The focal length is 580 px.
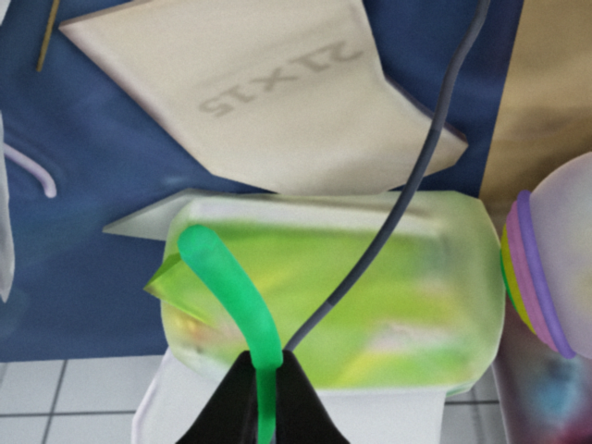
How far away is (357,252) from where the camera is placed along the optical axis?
0.894ft

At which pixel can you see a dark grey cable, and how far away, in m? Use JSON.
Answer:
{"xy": [383, 234], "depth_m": 0.198}

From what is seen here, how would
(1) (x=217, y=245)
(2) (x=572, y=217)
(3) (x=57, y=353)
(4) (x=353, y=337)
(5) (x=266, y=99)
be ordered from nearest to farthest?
(1) (x=217, y=245) → (2) (x=572, y=217) → (5) (x=266, y=99) → (4) (x=353, y=337) → (3) (x=57, y=353)

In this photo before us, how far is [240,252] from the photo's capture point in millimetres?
276

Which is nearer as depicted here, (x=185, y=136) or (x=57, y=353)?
(x=185, y=136)

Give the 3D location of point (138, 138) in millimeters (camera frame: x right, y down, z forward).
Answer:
(-76, -40, 280)

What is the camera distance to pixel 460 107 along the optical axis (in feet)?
0.878

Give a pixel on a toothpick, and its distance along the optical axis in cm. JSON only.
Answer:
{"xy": [45, 41], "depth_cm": 23.6}

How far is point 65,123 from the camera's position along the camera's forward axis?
27.3 centimetres

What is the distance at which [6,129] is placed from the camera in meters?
0.275

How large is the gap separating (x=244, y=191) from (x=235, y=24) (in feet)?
0.331

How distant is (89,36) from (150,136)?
0.059 m

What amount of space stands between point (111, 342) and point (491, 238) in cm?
28.7

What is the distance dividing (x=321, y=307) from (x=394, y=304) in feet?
0.228

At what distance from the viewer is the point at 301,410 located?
0.281 feet

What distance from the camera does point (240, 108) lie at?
261 mm

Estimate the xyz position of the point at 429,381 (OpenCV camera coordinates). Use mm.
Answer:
(68, 81, 296)

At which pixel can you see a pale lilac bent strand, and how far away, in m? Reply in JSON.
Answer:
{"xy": [46, 180], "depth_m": 0.294}

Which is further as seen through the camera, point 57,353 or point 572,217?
point 57,353

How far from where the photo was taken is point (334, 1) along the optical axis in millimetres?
219
